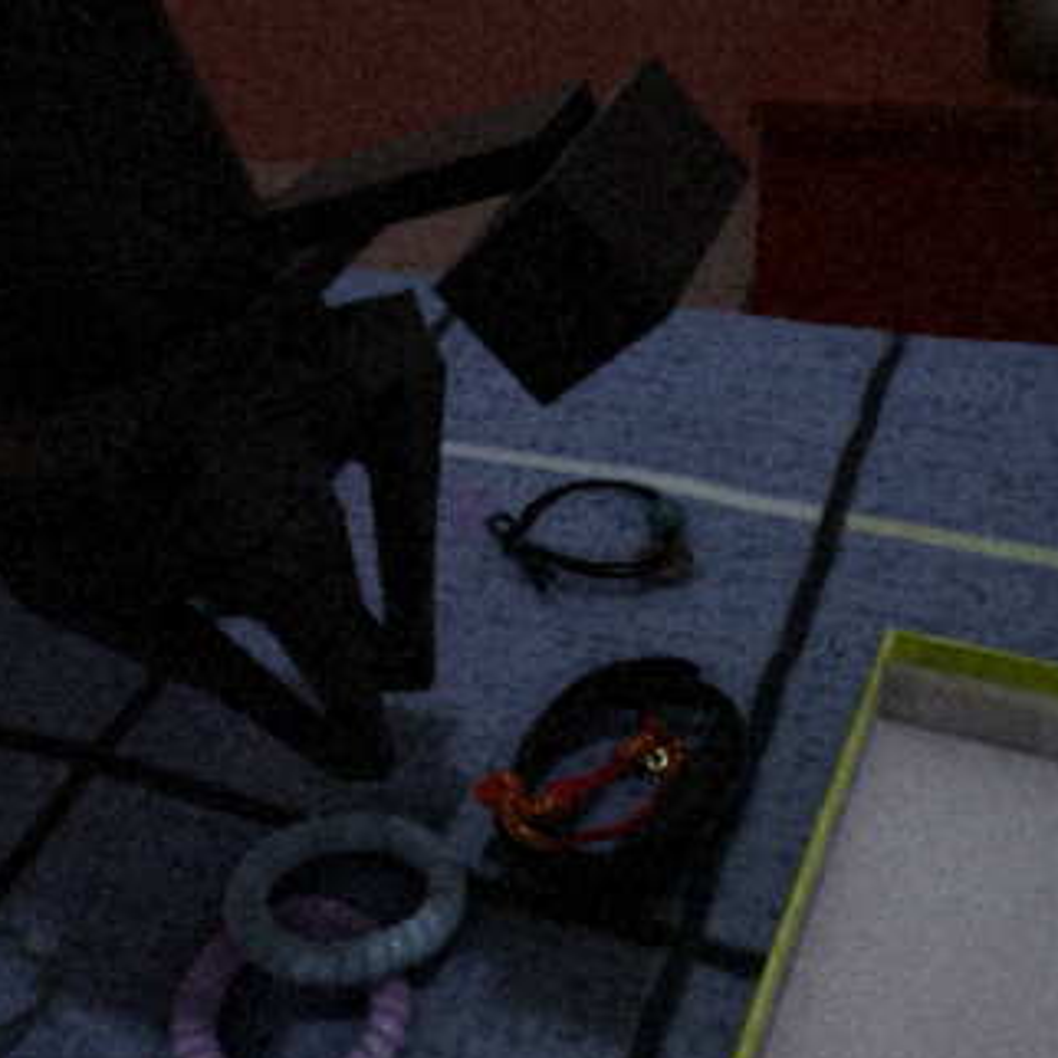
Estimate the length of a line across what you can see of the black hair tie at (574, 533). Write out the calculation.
Real size ≈ 5.8 cm
Endpoints: (500, 542), (686, 522)
Size in pixels = √((686 - 500)² + (542 - 522)²) = 187 px
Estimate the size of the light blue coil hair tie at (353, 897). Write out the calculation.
Real size ≈ 5.5 cm
Endpoints: (227, 919), (466, 879)
Size in pixels = √((466 - 227)² + (919 - 879)²) = 242 px
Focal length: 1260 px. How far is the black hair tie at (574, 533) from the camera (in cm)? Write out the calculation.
Distance = focal length × real size / size in pixels = 1260 × 5.8 / 187 = 39.1 cm
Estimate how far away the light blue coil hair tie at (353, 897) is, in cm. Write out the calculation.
Distance = focal length × real size / size in pixels = 1260 × 5.5 / 242 = 28.6 cm
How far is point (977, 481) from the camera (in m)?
0.40
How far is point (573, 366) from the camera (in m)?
0.17
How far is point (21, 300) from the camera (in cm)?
18.9
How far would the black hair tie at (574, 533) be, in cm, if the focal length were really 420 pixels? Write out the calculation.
Distance = focal length × real size / size in pixels = 420 × 5.8 / 187 = 13.0 cm
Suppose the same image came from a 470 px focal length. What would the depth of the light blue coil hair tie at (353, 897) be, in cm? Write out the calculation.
Distance = focal length × real size / size in pixels = 470 × 5.5 / 242 = 10.7 cm
